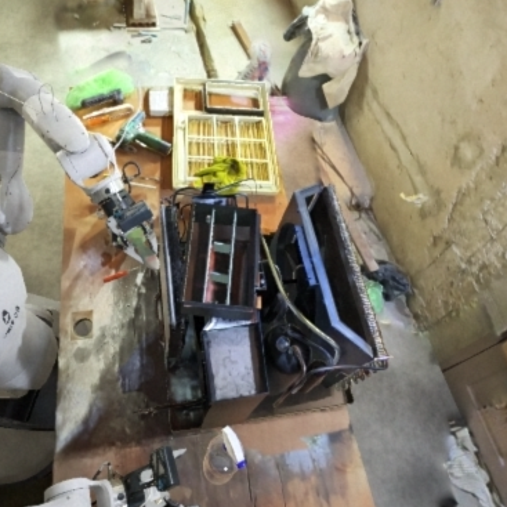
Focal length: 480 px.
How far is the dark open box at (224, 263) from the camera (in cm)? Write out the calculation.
True size ≈ 24.9 cm
Edge pixels: (218, 317), (231, 206)
Size in the image = √((231 - 218)² + (317 - 206)²) = 112 px
Depth = focal length · true size / size in the image = 480 · 24.9 / 112 = 106.7 cm
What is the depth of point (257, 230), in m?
1.08
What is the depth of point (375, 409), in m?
2.04
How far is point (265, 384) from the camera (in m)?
0.98
